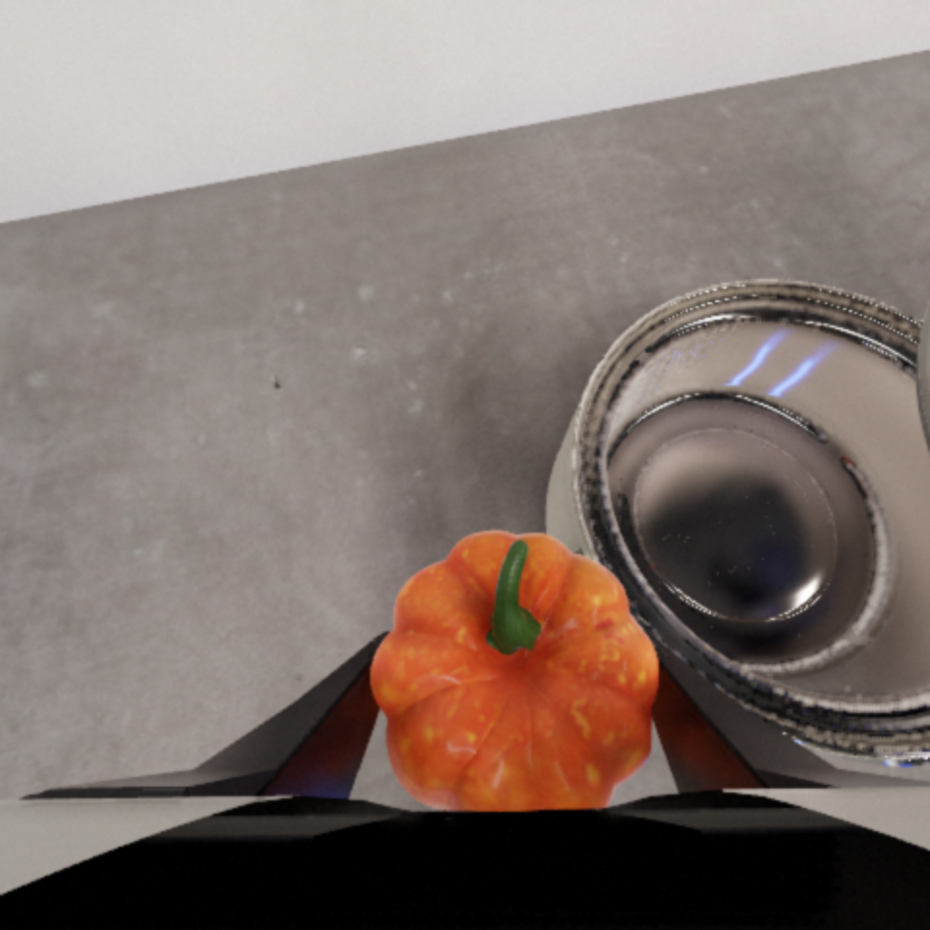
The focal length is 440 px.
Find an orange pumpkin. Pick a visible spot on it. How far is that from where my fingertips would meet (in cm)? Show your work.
Where the fingertips would meet: pixel (514, 649), depth ~ 14.0 cm
Orange pumpkin: pixel (487, 669), depth ~ 10.7 cm
Forward = object depth - fingertip depth = 10.7 - 14.0 = -3.3 cm
Right of the fingertips ~ -0.7 cm
Down from the fingertips ~ -0.8 cm
Total distance = sqrt(forward**2 + right**2 + down**2) = sqrt((-3.3)**2 + (-0.7)**2 + (-0.8)**2) = 3.5 cm
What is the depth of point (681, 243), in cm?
44.5
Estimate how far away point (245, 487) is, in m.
0.351
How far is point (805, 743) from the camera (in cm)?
16.9
